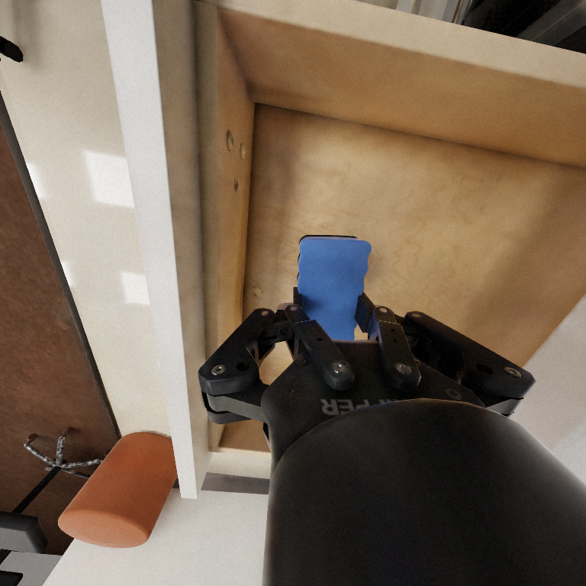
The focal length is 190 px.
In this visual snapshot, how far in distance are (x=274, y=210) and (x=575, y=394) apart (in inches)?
10.11

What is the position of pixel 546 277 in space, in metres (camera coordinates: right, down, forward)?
(0.315, -0.019, 0.237)

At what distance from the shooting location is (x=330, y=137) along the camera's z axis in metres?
0.184

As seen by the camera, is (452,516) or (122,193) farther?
(122,193)

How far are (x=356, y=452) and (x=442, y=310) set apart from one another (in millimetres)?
292

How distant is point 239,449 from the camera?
0.242 metres

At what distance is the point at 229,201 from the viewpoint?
14.8 centimetres

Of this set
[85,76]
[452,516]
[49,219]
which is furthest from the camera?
[49,219]

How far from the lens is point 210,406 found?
8.1 centimetres

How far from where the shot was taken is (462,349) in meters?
0.093

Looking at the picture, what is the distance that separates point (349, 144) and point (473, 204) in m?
0.148

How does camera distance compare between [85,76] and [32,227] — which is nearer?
[85,76]

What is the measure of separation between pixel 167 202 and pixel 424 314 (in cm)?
16.2

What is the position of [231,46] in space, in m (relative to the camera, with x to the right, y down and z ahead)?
(-0.036, -0.146, 0.113)

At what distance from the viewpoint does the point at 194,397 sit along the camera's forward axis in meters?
0.169

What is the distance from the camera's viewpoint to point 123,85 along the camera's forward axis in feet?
0.263

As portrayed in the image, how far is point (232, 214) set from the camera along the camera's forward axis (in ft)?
0.525
